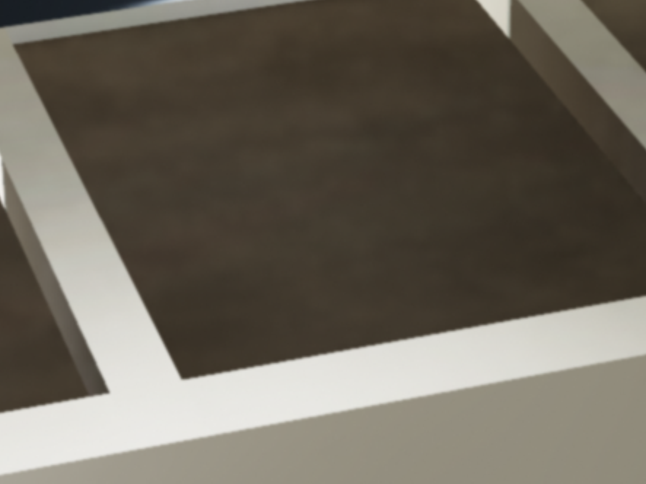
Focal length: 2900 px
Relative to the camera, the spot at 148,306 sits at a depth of 1.72 meters.
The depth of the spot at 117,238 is 1.79 meters.
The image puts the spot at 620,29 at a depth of 2.03 meters.
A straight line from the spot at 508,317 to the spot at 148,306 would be 0.21 meters long.
